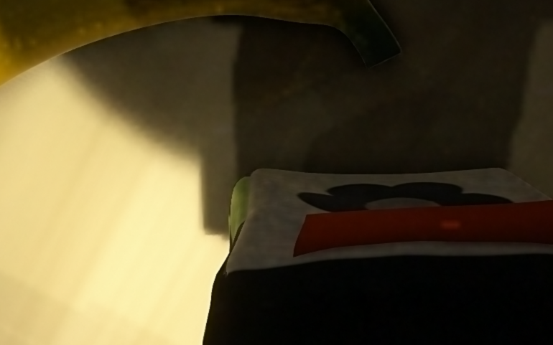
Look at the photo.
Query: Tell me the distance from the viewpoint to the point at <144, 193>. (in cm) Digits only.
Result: 20.8
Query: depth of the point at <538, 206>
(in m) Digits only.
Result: 0.123
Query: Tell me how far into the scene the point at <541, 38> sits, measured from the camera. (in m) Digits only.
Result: 0.201
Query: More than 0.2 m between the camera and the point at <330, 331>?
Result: Nope.
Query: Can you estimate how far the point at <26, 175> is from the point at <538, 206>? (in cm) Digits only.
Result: 14.8
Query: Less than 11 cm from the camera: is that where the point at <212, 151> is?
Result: Nope.
